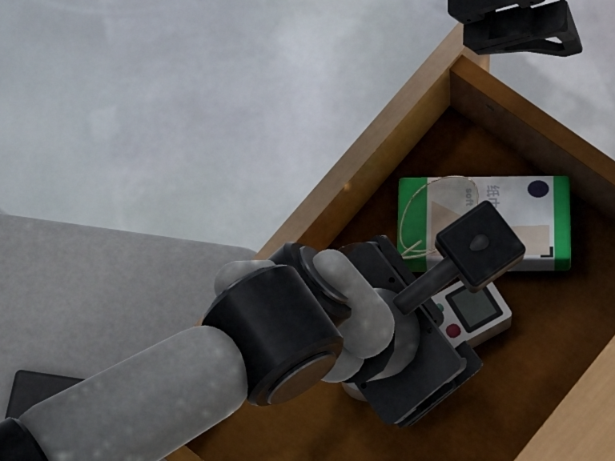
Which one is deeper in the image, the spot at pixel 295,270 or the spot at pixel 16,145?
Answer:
I think the spot at pixel 16,145.
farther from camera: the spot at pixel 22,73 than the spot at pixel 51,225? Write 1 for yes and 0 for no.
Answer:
1
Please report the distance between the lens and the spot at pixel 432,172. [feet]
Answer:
That's 4.9 ft.
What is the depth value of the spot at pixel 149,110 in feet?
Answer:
That's 6.2 ft.
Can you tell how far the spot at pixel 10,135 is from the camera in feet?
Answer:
6.2 ft or so.
